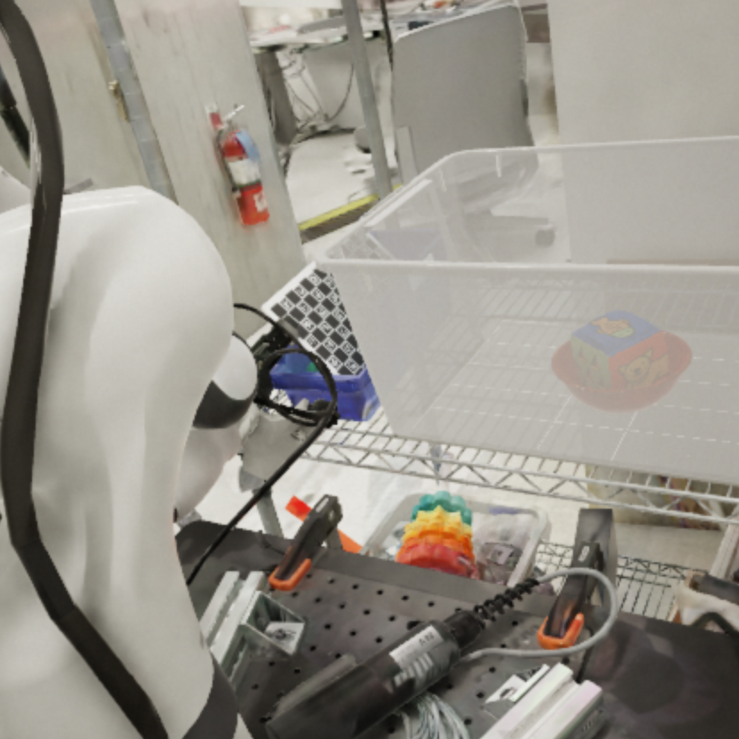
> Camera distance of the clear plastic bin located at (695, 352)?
792 millimeters
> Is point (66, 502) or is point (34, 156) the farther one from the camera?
point (66, 502)
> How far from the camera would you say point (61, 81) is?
2683 millimeters
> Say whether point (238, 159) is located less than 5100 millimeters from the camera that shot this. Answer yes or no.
yes
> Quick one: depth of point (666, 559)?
1789 millimeters
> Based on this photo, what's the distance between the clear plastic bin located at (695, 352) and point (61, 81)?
2426 millimeters
